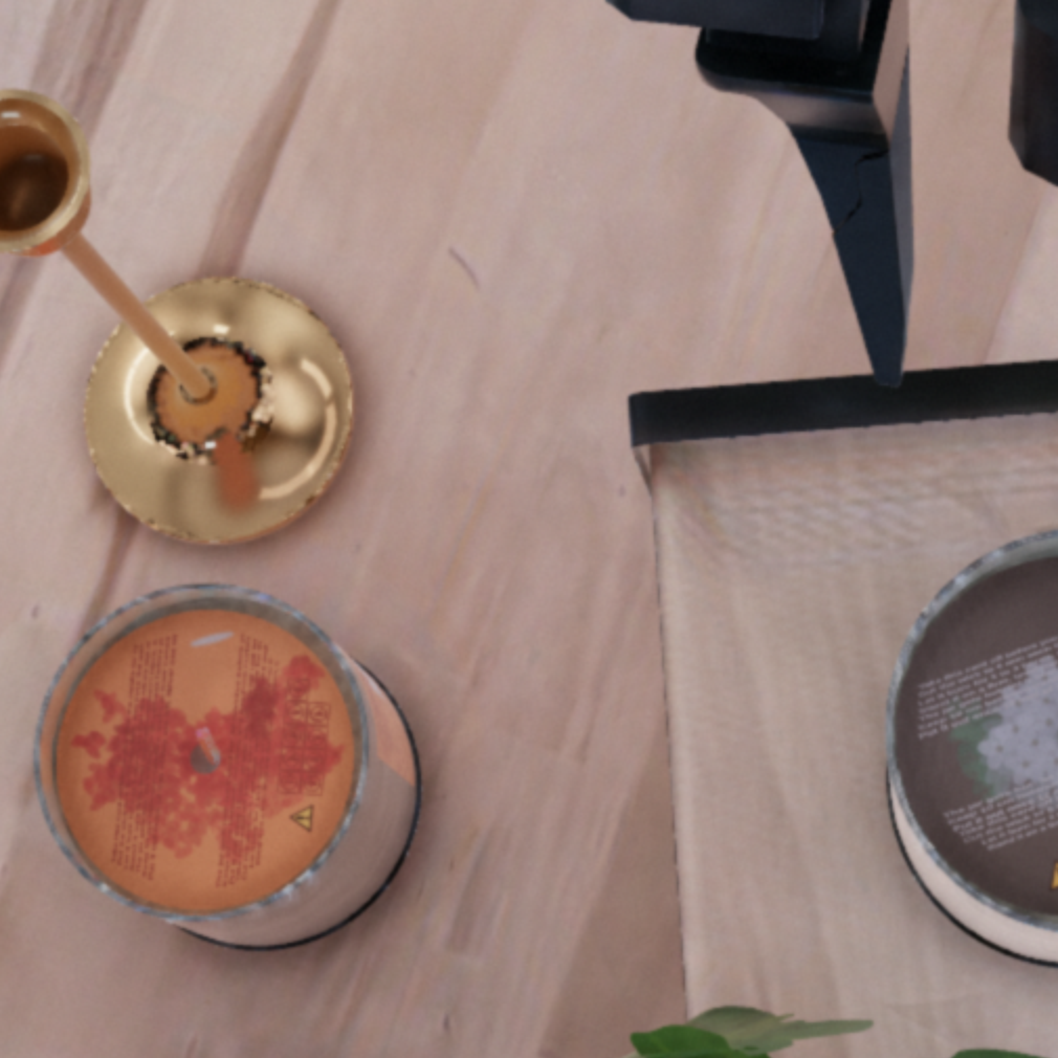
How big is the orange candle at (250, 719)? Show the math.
Actual size ≈ 7.6 cm
Edges: (162, 919), (298, 612)
Apparent size = √((298 - 162)² + (919 - 612)²) = 336 px
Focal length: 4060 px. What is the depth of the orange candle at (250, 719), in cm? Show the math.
Depth = focal length · actual size / apparent size = 4060 · 7.6 / 336 = 91.8 cm
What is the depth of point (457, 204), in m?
1.028
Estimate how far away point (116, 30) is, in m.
1.043
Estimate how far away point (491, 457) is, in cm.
101.2
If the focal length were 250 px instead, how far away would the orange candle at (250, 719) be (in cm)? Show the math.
Depth = focal length · actual size / apparent size = 250 · 7.6 / 336 = 5.7 cm
